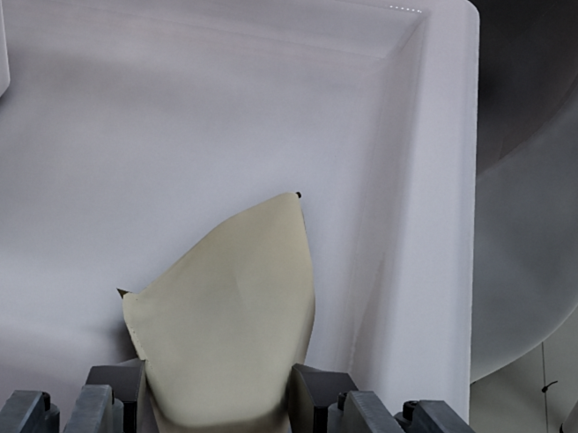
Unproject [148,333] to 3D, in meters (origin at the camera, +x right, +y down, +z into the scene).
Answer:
(-0.040, 0.034, 0.229)

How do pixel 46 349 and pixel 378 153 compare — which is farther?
pixel 378 153

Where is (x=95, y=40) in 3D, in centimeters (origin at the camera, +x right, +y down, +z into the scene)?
(-9.1, -8.3, 37.1)

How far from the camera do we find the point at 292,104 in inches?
13.68

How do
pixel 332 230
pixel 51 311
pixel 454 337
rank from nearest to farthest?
1. pixel 454 337
2. pixel 51 311
3. pixel 332 230

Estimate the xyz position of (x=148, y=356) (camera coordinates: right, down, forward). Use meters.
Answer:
(-0.039, 0.039, 0.220)

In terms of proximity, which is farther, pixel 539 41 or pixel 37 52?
pixel 539 41

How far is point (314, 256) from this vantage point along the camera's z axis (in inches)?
11.06

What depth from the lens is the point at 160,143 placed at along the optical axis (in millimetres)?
318

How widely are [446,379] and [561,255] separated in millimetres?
753

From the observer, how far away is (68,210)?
0.284 meters

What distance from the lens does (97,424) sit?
13.3 cm

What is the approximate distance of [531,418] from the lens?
118.4cm

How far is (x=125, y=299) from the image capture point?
0.771 ft

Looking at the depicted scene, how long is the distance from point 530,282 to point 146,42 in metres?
0.674

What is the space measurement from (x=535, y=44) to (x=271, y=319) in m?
0.801

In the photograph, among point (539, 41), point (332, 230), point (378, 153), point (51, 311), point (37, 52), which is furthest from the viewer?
point (539, 41)

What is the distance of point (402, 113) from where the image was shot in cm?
32.1

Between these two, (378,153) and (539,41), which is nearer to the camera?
(378,153)

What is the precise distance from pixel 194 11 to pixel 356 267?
0.174 meters

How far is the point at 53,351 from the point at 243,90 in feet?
0.510

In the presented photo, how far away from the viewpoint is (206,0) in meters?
0.380
